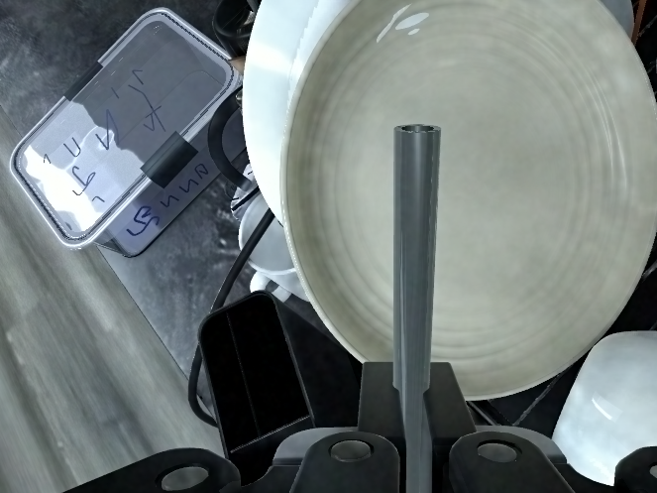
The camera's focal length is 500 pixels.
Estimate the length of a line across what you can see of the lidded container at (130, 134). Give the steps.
Actual size ~ 20.6 cm
Edges: (76, 80), (196, 199)
Apparent size = sqrt((196 - 76)**2 + (199 - 80)**2) = 169 px
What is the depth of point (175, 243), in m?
0.579
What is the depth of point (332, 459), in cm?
5.9
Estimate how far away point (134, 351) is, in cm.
160.7
